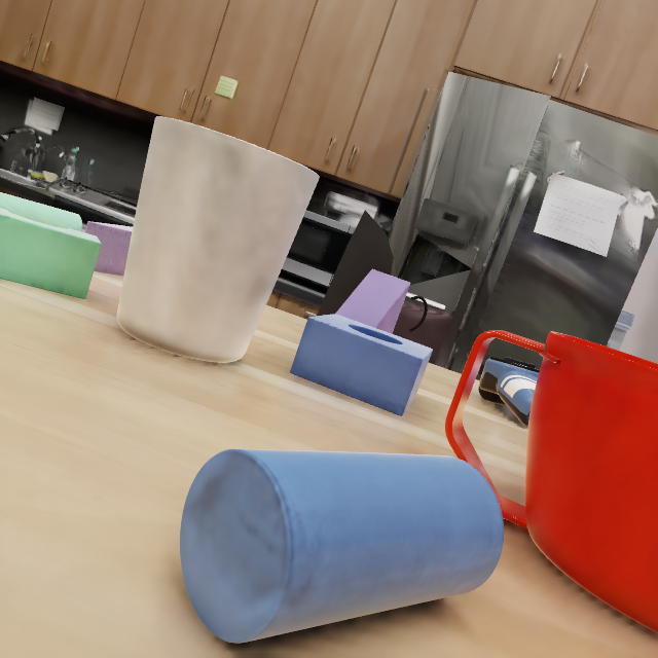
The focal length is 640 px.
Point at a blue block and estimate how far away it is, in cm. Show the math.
Position in the image: (376, 377)
Opposite edges: (300, 339), (420, 383)
Span in the image = √((420 - 300)² + (383 - 339)²) = 128 px
Physical span ≈ 8.0 cm
Distance = focal length · physical span / span in the image = 640 · 8.0 / 128 = 40.0 cm
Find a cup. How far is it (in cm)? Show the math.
Position in the image: (192, 223)
Opposite edges: (169, 352), (239, 140)
Span in the image = √((239 - 169)² + (352 - 140)²) = 223 px
Physical span ≈ 11.7 cm
Distance = focal length · physical span / span in the image = 640 · 11.7 / 223 = 33.6 cm
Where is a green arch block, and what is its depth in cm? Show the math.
Position in the image: (21, 240)
Opposite edges: (33, 286), (50, 226)
Span in the image = √((50 - 33)² + (286 - 226)²) = 62 px
Physical span ≈ 3.9 cm
Distance = focal length · physical span / span in the image = 640 · 3.9 / 62 = 40.3 cm
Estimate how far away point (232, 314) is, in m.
0.351
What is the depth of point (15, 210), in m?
0.501
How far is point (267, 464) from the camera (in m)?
0.130
